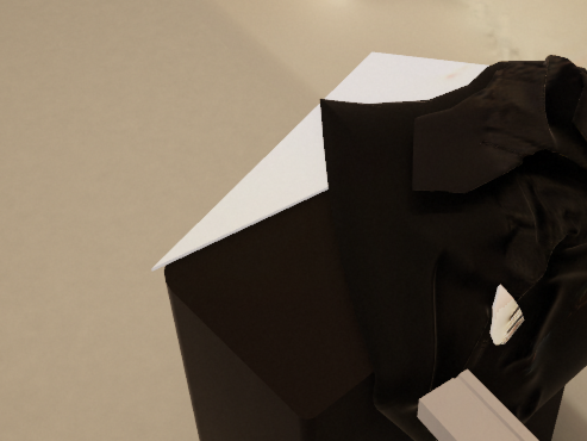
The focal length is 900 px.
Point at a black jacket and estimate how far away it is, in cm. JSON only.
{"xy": [549, 243], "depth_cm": 71.6}
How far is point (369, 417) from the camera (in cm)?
72.8
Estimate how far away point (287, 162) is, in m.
0.863
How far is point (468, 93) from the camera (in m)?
0.918
